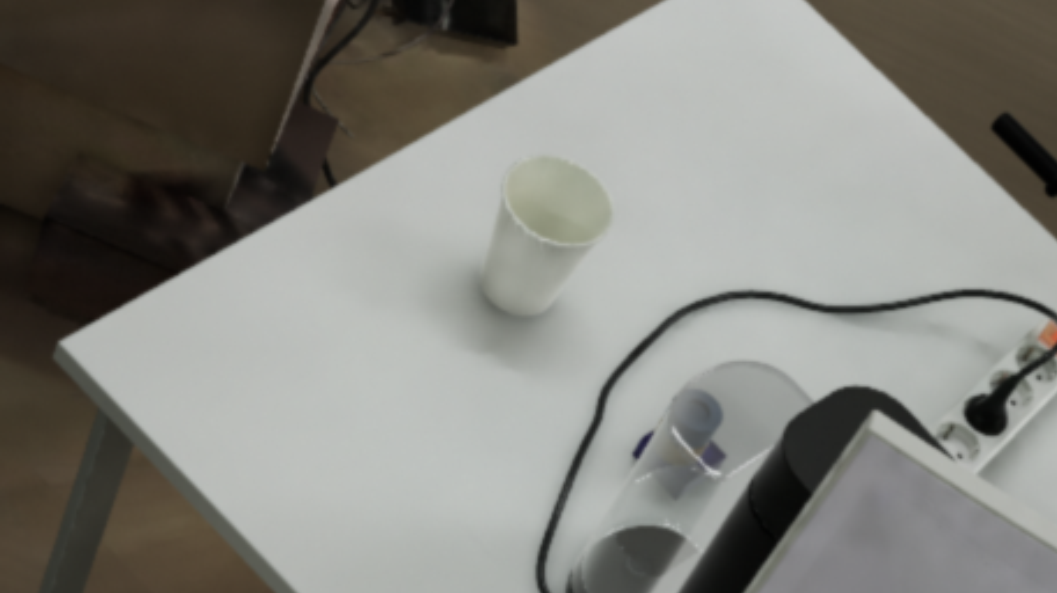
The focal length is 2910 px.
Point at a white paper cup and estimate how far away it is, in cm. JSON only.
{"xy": [550, 232], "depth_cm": 226.8}
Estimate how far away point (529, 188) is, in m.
2.234
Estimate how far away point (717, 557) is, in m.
1.978
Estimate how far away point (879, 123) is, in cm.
252.5
